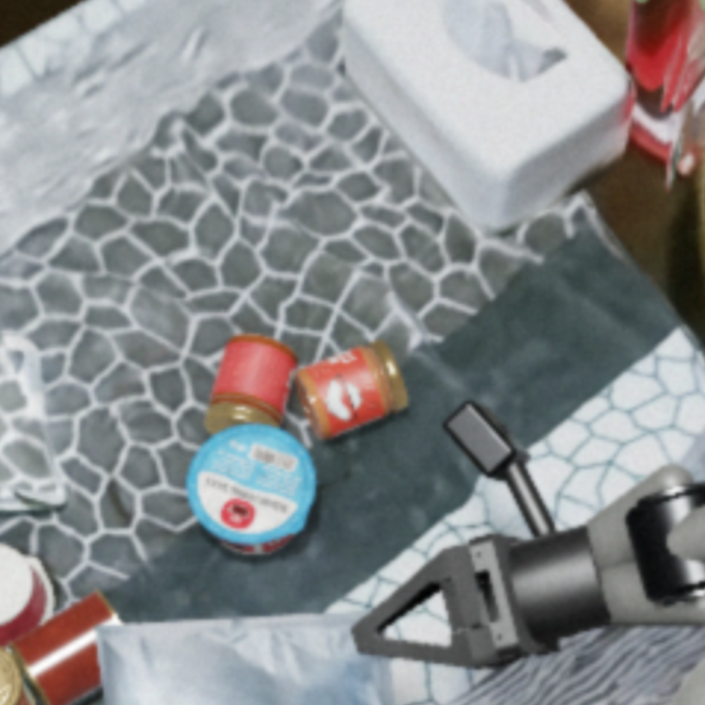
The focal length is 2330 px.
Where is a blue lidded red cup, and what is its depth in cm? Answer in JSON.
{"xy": [261, 473], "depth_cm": 146.9}
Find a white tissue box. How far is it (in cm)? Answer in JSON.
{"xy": [479, 101], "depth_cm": 153.0}
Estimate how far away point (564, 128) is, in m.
1.522
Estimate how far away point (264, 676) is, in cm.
125.8
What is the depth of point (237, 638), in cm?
126.3
